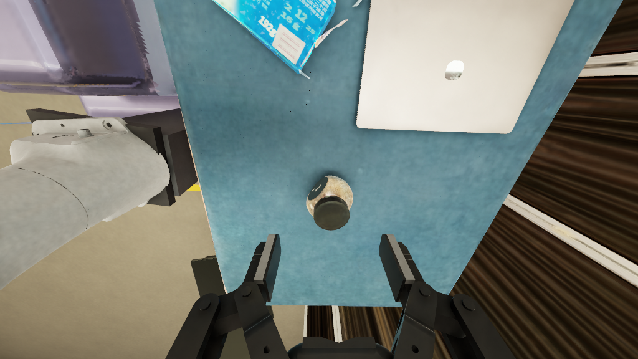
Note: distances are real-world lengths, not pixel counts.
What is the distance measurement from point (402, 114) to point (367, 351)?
1.152 ft

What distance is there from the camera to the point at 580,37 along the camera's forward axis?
1.013ft

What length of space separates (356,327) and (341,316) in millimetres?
122

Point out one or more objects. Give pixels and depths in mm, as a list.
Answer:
- jar [315,195]: 365 mm

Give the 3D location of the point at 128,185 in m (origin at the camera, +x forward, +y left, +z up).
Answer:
(0.310, 0.314, -0.010)

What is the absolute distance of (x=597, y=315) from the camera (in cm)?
57.1

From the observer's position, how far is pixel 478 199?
447 millimetres

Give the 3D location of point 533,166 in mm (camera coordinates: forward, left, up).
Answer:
(815, -929, 55)

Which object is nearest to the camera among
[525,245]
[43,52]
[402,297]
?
[402,297]

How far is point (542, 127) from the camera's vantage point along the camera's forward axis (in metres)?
0.374

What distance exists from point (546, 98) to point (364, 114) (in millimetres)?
343

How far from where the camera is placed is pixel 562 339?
590 millimetres

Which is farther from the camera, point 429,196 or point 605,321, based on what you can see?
point 605,321

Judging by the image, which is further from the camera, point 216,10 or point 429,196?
point 429,196

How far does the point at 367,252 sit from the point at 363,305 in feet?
0.802

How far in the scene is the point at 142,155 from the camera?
33.8 cm

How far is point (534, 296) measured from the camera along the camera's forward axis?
68.5 centimetres

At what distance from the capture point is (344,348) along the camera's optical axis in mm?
78
